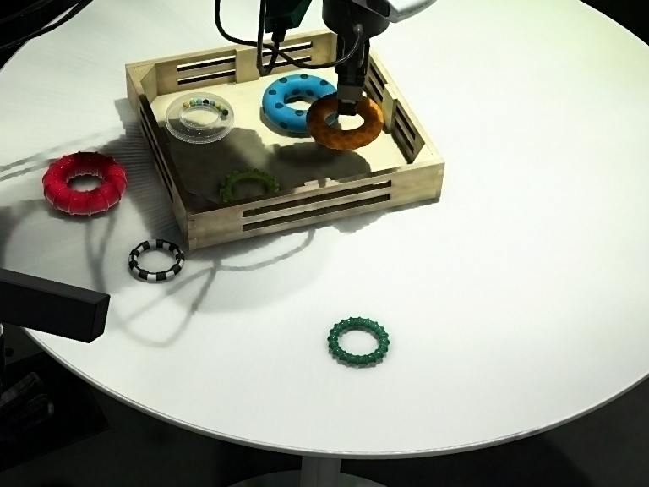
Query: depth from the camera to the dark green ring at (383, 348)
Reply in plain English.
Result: From the lens, the dark green ring at (383, 348) is about 4.7 ft away.
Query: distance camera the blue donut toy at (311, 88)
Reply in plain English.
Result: Seen from the camera, the blue donut toy at (311, 88) lies at a depth of 5.6 ft.
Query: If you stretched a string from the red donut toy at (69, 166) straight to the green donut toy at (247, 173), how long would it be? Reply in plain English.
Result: Measured point to point, the red donut toy at (69, 166) and the green donut toy at (247, 173) are 0.7 ft apart.
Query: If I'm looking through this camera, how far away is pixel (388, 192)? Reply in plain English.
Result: Along the camera's viewing axis, pixel (388, 192) is 5.2 ft out.
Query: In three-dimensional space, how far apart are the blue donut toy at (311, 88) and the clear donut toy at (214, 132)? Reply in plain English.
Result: The 3D distance between the blue donut toy at (311, 88) and the clear donut toy at (214, 132) comes to 0.5 ft.
